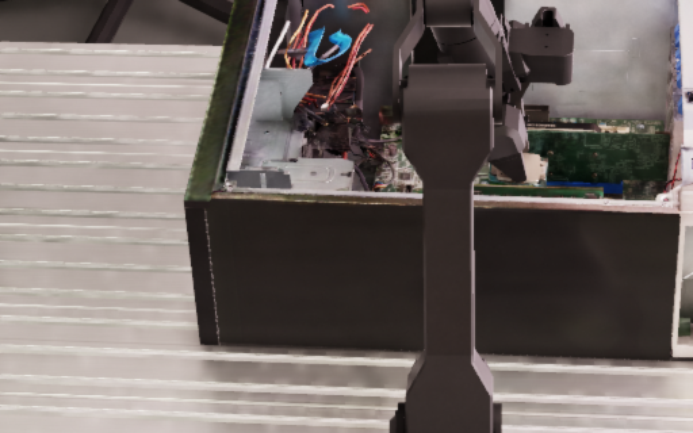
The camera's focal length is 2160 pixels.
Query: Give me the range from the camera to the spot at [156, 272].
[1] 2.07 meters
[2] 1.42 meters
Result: [1]
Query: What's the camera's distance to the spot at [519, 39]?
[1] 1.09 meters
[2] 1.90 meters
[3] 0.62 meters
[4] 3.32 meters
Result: [2]
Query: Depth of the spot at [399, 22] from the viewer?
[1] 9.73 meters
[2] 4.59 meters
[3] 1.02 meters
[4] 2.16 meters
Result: [4]
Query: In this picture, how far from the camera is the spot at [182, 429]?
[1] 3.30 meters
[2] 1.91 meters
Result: [2]
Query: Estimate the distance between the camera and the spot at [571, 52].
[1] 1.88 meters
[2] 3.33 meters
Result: [1]
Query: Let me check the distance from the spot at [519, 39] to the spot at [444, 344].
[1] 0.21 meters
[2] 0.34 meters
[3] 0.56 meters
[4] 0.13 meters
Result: [2]
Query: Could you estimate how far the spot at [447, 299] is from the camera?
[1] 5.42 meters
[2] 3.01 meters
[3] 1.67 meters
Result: [3]
